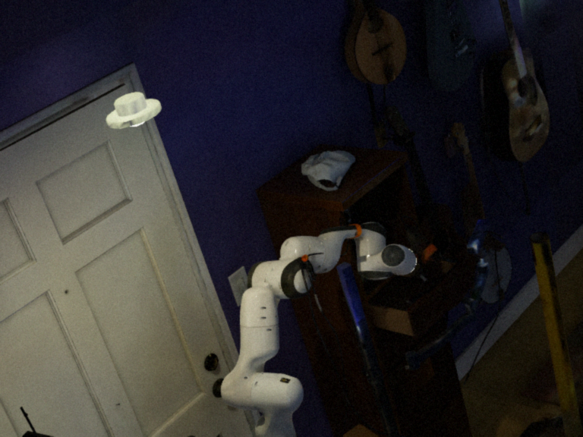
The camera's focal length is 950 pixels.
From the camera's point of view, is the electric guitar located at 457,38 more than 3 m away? Yes
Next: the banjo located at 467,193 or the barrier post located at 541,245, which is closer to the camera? The barrier post
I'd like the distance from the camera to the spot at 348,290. 2.47 m
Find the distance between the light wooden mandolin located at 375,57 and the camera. 3.56 m
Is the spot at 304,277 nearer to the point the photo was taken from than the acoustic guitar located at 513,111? Yes
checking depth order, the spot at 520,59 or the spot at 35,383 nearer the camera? The spot at 35,383
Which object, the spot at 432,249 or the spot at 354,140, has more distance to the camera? The spot at 354,140
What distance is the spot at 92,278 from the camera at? 2.92 m
